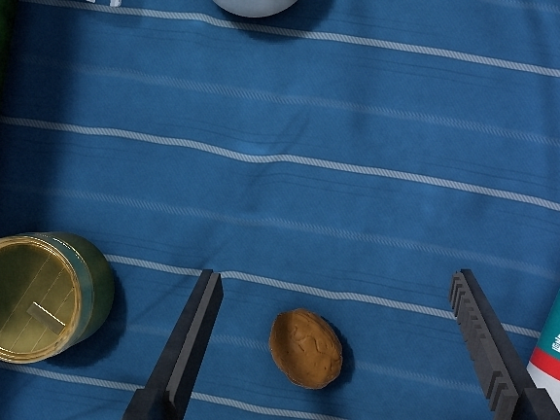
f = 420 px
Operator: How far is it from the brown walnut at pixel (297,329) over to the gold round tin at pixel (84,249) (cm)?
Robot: 12.2 cm
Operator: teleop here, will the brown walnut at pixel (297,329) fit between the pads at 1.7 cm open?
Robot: no
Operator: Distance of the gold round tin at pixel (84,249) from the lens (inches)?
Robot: 8.8 in
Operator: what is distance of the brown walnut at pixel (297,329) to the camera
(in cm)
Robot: 20.2 cm
